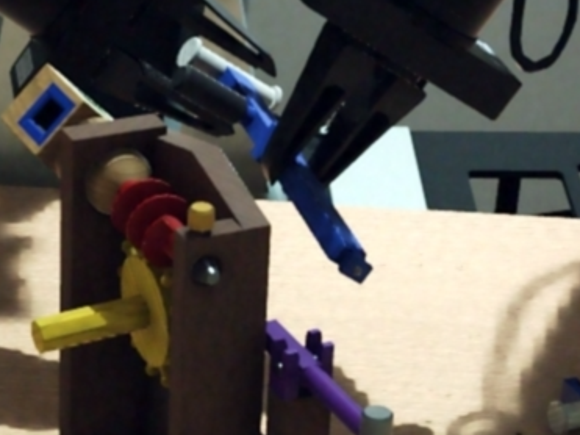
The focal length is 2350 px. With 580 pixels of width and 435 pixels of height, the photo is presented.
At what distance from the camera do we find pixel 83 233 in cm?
87.4

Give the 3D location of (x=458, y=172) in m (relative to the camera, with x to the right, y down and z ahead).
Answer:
(0.100, -0.026, 1.394)

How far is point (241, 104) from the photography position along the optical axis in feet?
3.33

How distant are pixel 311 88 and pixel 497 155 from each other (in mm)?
461

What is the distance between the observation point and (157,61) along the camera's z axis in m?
1.32

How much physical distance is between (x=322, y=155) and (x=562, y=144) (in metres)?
0.46

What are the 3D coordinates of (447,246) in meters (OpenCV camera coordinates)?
(0.080, 0.015, 1.195)

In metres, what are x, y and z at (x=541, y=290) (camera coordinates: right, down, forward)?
(0.124, 0.036, 1.157)

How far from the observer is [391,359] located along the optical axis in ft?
3.57

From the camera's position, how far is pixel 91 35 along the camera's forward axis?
100.3 cm

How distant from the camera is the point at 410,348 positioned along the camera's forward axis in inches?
43.24

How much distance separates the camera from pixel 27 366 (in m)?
1.06

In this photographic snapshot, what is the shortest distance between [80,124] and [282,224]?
337 millimetres

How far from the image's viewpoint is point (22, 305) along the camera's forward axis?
1.12 meters

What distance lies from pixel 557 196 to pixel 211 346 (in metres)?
1.72

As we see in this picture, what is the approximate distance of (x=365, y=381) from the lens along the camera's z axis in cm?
106.9

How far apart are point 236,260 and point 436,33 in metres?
0.17
